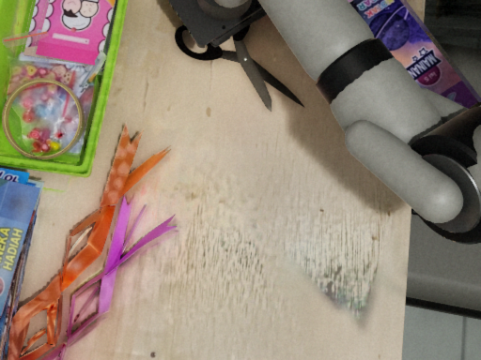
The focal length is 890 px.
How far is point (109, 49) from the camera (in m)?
0.941
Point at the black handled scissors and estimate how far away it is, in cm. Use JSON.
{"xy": [261, 73], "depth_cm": 98.2}
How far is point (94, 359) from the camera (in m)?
0.927
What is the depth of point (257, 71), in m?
0.981
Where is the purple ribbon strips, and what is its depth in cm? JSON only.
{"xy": [120, 232], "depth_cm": 94.1}
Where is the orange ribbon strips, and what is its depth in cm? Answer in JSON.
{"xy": [17, 334], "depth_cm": 90.5}
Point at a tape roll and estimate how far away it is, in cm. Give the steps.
Location: (7, 130)
Opposite edges: (43, 78), (43, 160)
Size in the image = 160 − 78 = 82 px
True size ≈ 8.9 cm
Distance from the camera = focal length × true size / size in the image = 890 × 8.9 / 82 = 96.6 cm
